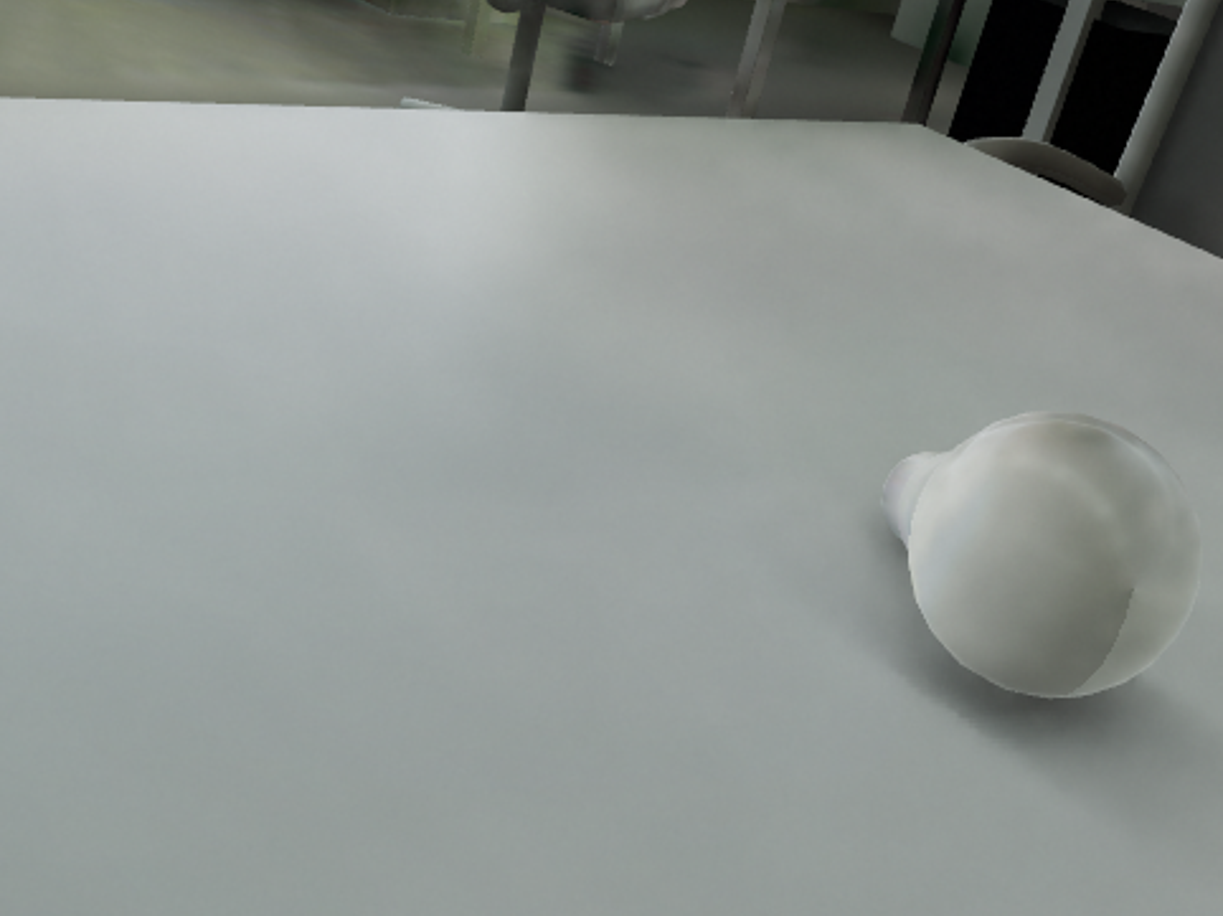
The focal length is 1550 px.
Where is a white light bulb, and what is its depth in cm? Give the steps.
Position in the image: (1077, 569)
Endpoints: (918, 605), (1192, 502)
Apparent span = √((1192 − 918)² + (605 − 502)²) = 293 px
Real span ≈ 6.3 cm
Distance from the camera = focal length × real span / apparent span = 1550 × 6.3 / 293 = 33.3 cm
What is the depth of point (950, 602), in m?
0.340
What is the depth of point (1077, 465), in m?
0.331
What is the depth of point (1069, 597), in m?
0.325
